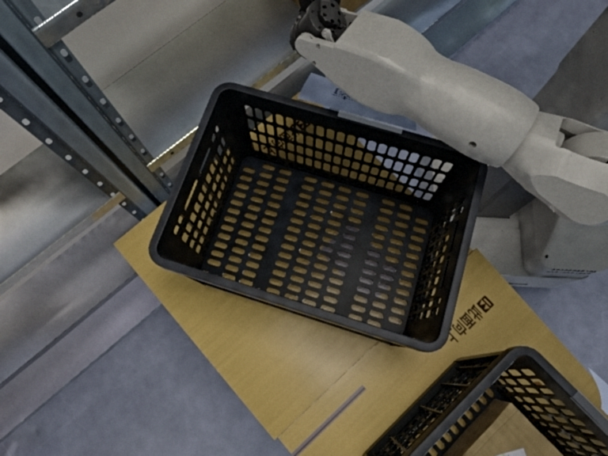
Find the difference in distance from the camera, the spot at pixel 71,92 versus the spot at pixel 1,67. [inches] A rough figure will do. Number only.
4
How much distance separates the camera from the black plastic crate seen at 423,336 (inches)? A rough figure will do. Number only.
30
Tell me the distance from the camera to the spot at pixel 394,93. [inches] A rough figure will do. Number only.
25
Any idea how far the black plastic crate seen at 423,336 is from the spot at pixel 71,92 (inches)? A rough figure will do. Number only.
25
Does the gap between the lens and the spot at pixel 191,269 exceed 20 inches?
yes
